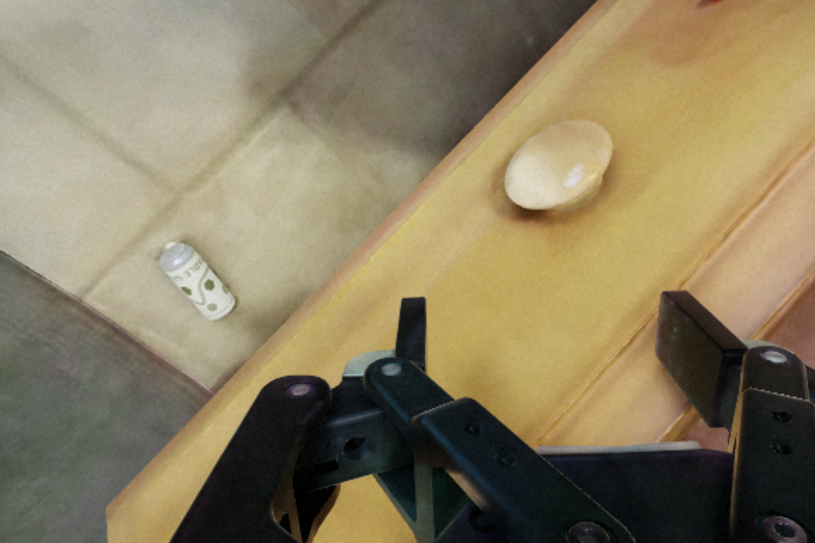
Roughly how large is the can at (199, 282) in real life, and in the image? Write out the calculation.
True size ≈ 9.6 cm
Edges: (169, 249), (226, 313)
Size in pixels = √((226 − 169)² + (313 − 249)²) = 86 px
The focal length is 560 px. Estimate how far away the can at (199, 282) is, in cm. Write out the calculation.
Distance from the camera = focal length × true size ÷ size in pixels = 560 × 9.6 ÷ 86 = 62.5 cm
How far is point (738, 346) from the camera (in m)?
0.131
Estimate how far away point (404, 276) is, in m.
0.255
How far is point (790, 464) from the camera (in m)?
0.084
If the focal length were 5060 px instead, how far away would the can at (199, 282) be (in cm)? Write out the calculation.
Distance from the camera = focal length × true size ÷ size in pixels = 5060 × 9.6 ÷ 86 = 564.8 cm
